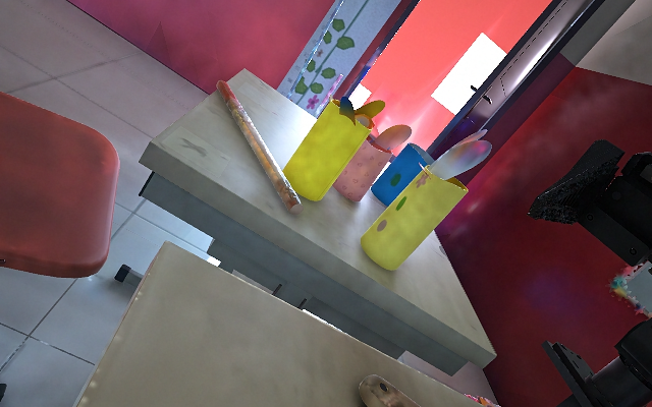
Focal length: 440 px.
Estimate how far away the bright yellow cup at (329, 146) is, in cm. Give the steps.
Actual span ≈ 13.3 cm
Opposite edges: (299, 194), (353, 109)
Span in the image = √((353 - 299)² + (194 - 109)²) = 101 px
Distance = focal length × actual span / span in the image = 440 × 13.3 / 101 = 57.9 cm
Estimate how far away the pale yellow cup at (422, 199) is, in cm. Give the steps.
Actual span ≈ 21.2 cm
Opposite edges: (370, 259), (486, 129)
Span in the image = √((486 - 370)² + (259 - 129)²) = 174 px
Distance = focal length × actual span / span in the image = 440 × 21.2 / 174 = 53.6 cm
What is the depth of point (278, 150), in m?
0.677
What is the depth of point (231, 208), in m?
0.475
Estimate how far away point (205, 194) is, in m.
0.469
